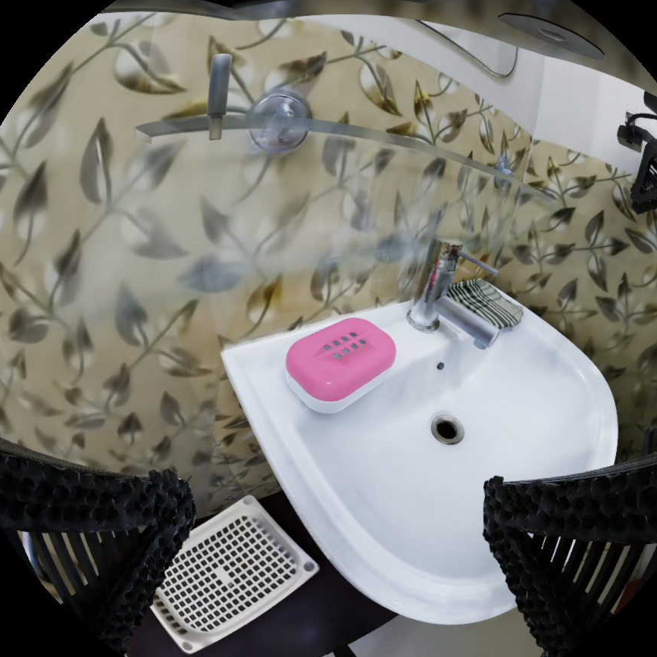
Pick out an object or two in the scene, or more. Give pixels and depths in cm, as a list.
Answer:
- chrome basin tap (439, 254): 31.2 cm
- pink soap case tray (313, 366): 24.7 cm
- cream plastic grid basket (233, 545): 33.7 cm
- white soap case lid (336, 407): 24.9 cm

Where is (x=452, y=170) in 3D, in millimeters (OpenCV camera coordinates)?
(171, -223, 312)

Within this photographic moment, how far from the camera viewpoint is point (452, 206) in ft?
1.166

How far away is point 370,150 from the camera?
24.7cm

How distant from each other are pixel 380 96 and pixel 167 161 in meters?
0.215

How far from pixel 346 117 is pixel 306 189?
86 mm

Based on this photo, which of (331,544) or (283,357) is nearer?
(331,544)

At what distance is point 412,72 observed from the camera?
19.9cm

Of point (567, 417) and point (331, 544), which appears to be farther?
point (567, 417)

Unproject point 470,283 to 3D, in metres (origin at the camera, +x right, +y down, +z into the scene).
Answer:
(0.288, -0.092, 0.497)

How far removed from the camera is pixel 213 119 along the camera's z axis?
9.0cm

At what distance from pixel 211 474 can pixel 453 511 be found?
42.9 centimetres

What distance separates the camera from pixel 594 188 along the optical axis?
0.278m

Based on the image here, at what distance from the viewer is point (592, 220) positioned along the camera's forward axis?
0.997ft

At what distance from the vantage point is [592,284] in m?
0.340

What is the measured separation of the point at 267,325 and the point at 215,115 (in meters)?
0.250

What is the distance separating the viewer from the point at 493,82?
238mm

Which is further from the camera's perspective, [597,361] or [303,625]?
[597,361]
